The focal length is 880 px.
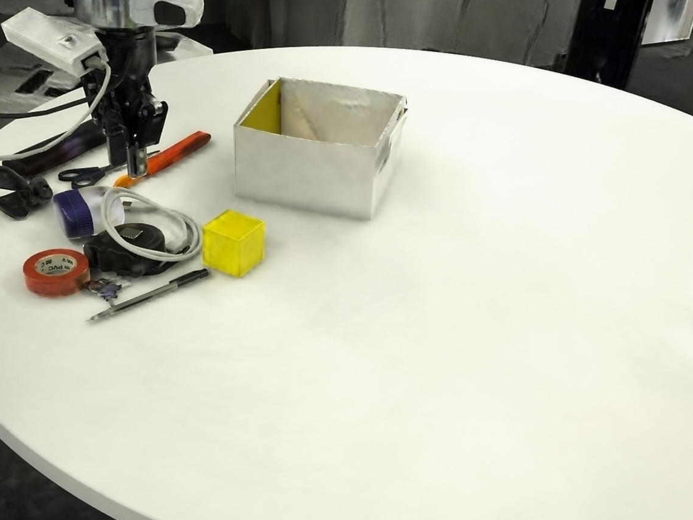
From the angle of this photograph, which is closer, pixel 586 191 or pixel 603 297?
pixel 603 297

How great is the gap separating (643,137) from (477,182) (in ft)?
1.131

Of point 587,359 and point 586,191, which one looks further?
point 586,191

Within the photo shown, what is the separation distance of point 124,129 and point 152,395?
323 millimetres

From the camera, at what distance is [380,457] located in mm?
745

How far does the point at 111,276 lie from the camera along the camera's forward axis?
94.3 cm

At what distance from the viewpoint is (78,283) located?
2.981 feet

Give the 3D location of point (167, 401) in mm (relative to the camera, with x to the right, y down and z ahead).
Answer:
(-159, 126, 783)

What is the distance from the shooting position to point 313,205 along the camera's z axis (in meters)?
1.094

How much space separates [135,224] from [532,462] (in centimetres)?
49.8

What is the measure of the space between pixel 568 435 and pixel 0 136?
2.819ft

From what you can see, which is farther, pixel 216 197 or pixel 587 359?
pixel 216 197

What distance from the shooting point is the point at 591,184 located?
1.221 m

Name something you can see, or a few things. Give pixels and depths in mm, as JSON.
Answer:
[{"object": "coiled white cable", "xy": [106, 220], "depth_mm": 941}, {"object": "black clip", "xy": [9, 180], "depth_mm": 1017}, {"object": "red tape roll", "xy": [40, 282], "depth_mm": 891}, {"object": "scissors", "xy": [90, 174], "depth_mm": 1122}, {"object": "white open box", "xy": [344, 170], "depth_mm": 1055}, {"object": "yellow block", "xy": [242, 250], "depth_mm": 941}]

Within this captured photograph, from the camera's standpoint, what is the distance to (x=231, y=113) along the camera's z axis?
1.335 metres

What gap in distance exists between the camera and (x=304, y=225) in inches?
41.97

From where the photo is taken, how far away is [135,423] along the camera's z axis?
2.482ft

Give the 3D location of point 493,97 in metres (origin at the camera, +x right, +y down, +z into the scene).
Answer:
(0.244, -0.272, 1.474)
